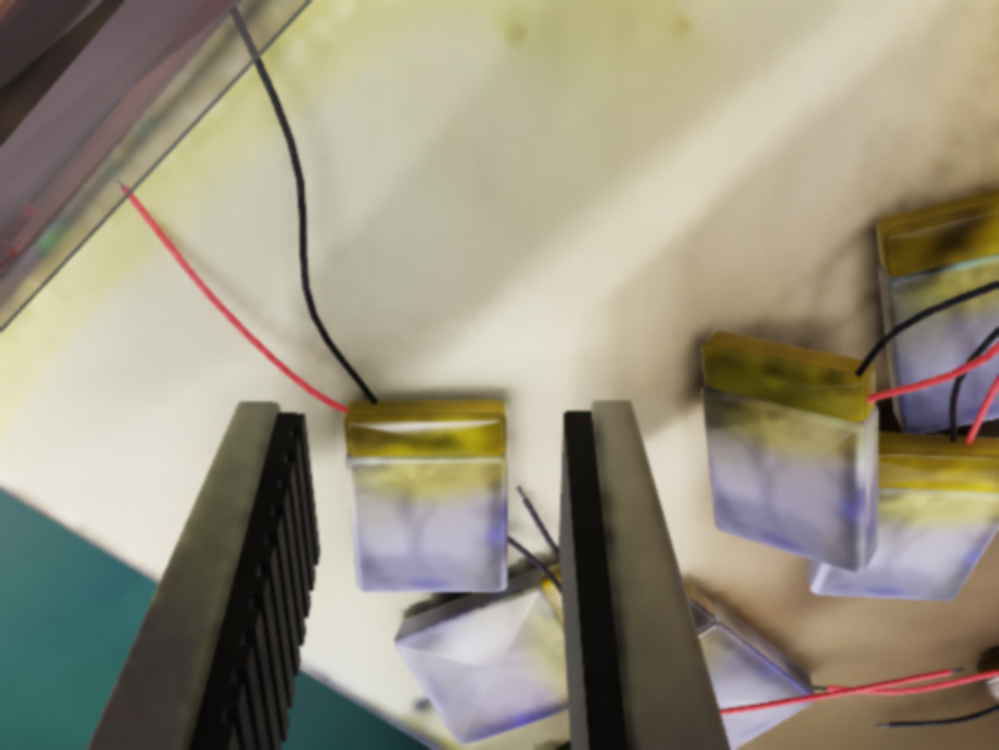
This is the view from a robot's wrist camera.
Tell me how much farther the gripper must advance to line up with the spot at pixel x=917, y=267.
10 millimeters
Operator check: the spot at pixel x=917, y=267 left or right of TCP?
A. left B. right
B
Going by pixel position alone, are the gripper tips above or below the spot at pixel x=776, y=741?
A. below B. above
B
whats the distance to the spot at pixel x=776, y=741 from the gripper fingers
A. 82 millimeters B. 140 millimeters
A
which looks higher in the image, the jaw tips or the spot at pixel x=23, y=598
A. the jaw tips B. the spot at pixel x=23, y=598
A
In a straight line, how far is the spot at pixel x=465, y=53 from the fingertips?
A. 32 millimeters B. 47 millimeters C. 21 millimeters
B
